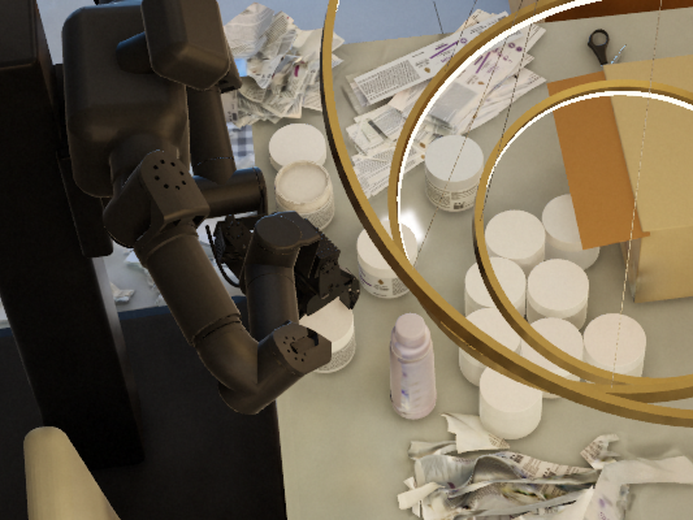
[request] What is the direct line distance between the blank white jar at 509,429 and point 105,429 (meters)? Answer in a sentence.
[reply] Measured in 3D, the distance from the blank white jar at 509,429 to point 105,429 is 0.8m.
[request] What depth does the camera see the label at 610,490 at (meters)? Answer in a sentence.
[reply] The distance between the lens and the label at 610,490 is 3.3m.
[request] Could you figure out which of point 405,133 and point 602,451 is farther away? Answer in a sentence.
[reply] Of point 405,133 and point 602,451, the camera is farther from point 602,451.
